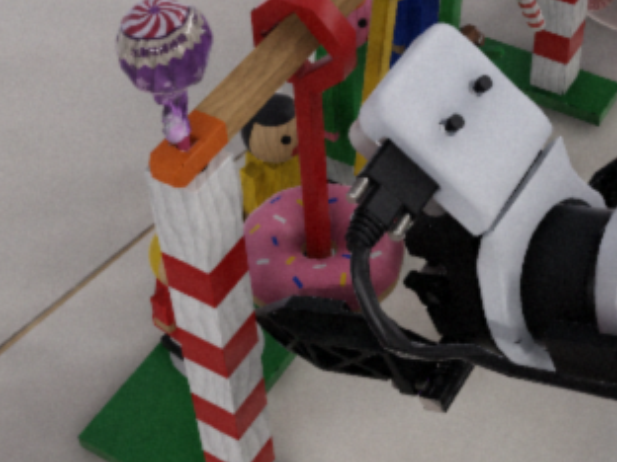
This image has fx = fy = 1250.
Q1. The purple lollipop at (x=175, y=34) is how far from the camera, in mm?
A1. 331 mm

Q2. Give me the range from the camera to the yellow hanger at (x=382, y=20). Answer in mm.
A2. 469 mm

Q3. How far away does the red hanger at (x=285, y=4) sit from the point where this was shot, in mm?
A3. 403 mm

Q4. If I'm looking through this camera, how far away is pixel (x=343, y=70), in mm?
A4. 409 mm

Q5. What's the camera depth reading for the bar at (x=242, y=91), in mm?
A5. 389 mm

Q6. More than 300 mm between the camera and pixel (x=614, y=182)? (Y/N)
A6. Y

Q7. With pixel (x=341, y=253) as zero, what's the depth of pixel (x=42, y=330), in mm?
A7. 123 mm

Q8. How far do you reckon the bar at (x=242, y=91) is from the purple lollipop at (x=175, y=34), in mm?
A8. 60 mm

